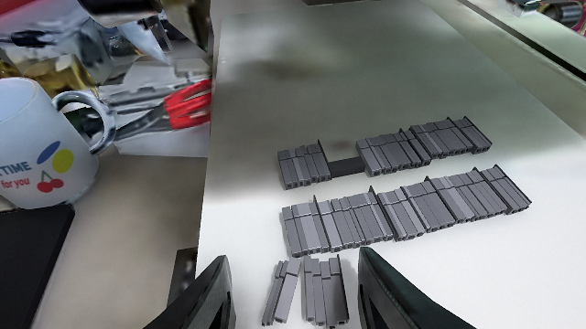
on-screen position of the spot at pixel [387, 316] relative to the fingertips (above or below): below
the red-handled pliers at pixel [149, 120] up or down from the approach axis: down
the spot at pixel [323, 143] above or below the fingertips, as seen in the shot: above
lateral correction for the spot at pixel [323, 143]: right
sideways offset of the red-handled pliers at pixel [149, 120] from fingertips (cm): 16.4 left
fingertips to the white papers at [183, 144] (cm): 25.8
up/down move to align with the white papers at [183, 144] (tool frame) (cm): 4.5 down
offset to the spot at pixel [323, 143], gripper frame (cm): 2.1 right, 1.6 up, 7.8 forward
